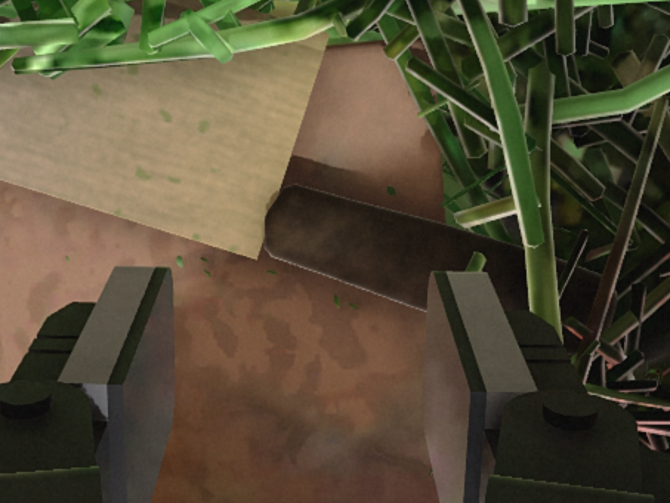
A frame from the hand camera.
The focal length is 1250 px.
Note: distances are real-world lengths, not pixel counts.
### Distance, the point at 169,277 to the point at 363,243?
About 21.9cm.

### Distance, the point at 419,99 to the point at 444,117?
About 1.3cm.

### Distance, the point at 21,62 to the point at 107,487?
About 23.7cm.

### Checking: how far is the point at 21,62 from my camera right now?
About 33.8cm.

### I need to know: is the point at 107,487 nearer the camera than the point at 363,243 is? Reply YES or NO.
YES.

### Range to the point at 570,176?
About 39.0cm.

